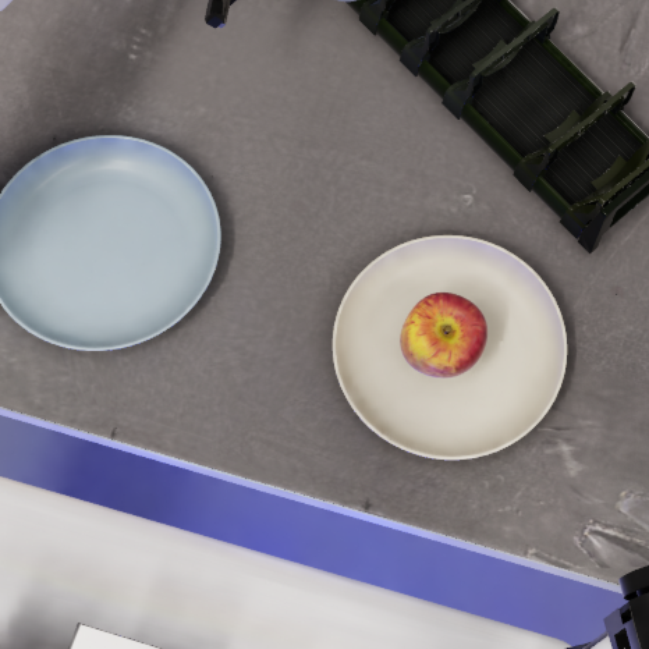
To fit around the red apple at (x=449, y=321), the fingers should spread 0.07 meters.
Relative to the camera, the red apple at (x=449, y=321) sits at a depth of 1.17 meters.
